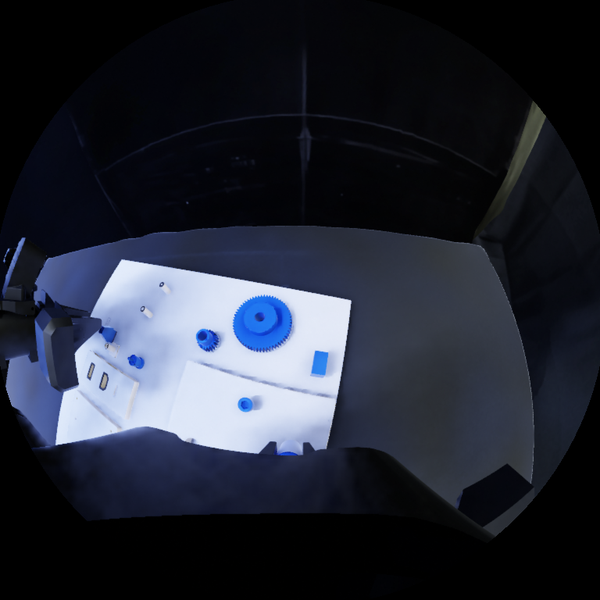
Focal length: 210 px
**Let me know the depth of the blue rectangular plug located at 319,366. [cm]**
17.6

**I want the one farther from the camera, pixel 237,416 or pixel 159,352.**
pixel 159,352

**Give me the depth of pixel 122,315. [cm]**
22.5

**hey which is further back, pixel 119,283 or the large blue gear located at 263,331**
pixel 119,283

**At what distance from the camera does pixel 126,379 appear, in cm?**
17.6

**Find the distance between pixel 430,361 and the camera. [cm]**
20.6

**Camera distance of pixel 426,432, in cm?**
16.6

